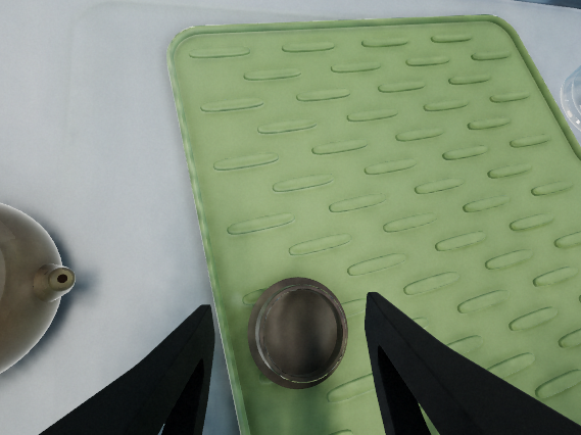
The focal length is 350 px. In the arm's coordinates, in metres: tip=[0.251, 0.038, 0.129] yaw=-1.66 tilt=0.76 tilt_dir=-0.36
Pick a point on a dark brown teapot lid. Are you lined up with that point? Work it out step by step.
Dark brown teapot lid: pixel (284, 346)
Going straight down, the gripper lands at: (252, 310)
Offset right in the image ≈ 0.017 m
Offset up in the image ≈ -0.018 m
Image right, in the arm's axes = (cos(yaw), sin(yaw)) = (cos(-1.66), sin(-1.66)) = (-0.089, -0.996)
Image up, in the arm's axes = (-sin(yaw), cos(yaw)) = (0.996, -0.089)
Move = offset right × image right + offset up × image up = 0.017 × (-0.089, -0.996) + (-0.018) × (0.996, -0.089) = (-0.019, -0.015) m
New position = tip + move = (0.251, 0.038) + (-0.019, -0.015) = (0.232, 0.023) m
Distance to move = √((-0.019)² + (-0.015)²) = 0.024 m
Lined up (within 0.02 m)? 0.024 ≥ 0.02, so no
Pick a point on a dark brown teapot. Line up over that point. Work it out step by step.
Dark brown teapot: pixel (34, 254)
Going straight down, the gripper lands at: (252, 310)
Offset right in the image ≈ -0.095 m
Offset up in the image ≈ 0.026 m
Image right, in the arm's axes = (cos(yaw), sin(yaw)) = (cos(-1.66), sin(-1.66)) = (-0.089, -0.996)
Image up, in the arm's axes = (-sin(yaw), cos(yaw)) = (0.996, -0.089)
Move = offset right × image right + offset up × image up = -0.095 × (-0.089, -0.996) + 0.026 × (0.996, -0.089) = (0.034, 0.092) m
New position = tip + move = (0.251, 0.038) + (0.034, 0.092) = (0.285, 0.130) m
Distance to move = √(0.034² + 0.092²) = 0.098 m
Lined up before the move (within 0.02 m)? 0.098 ≥ 0.02, so no
